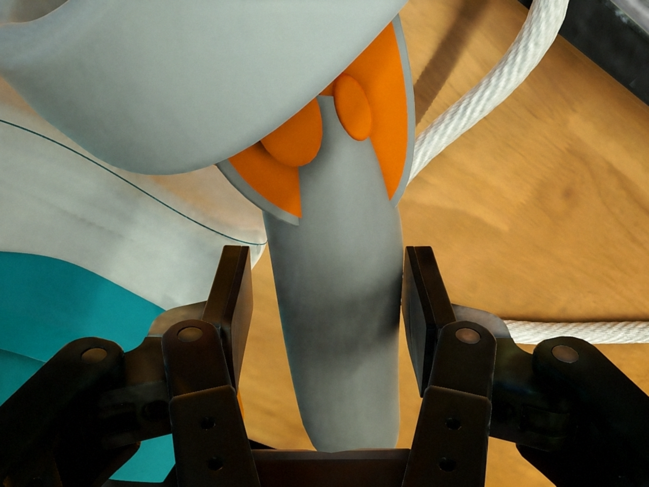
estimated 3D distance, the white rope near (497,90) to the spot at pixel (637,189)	182 mm
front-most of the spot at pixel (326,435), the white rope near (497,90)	The spot at pixel (326,435)
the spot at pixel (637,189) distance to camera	439 mm
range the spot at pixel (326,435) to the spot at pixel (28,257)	147 mm
